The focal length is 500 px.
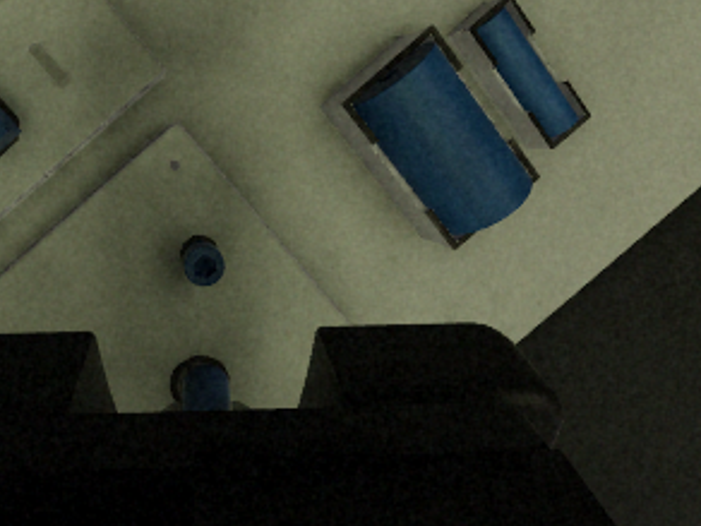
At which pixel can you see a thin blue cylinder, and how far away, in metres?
(500, 37), 0.185 metres

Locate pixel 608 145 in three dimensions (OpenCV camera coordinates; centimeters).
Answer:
(9.2, -5.0, 23.0)

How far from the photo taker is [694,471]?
304 mm

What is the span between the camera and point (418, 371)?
2.03 inches

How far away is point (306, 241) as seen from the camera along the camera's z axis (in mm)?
191

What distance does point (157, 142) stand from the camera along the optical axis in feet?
0.498

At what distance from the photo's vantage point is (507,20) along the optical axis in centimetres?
18.4

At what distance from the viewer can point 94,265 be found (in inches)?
6.05

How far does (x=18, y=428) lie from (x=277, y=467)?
2.1 centimetres

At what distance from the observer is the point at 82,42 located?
0.134 metres

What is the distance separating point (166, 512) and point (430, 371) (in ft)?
0.088

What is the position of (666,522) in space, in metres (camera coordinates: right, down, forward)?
(0.132, 0.115, 0.306)

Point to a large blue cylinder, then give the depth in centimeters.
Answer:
(481,174), 17.3 centimeters

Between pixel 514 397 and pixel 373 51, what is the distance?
0.158 meters

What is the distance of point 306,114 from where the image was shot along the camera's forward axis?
0.585ft
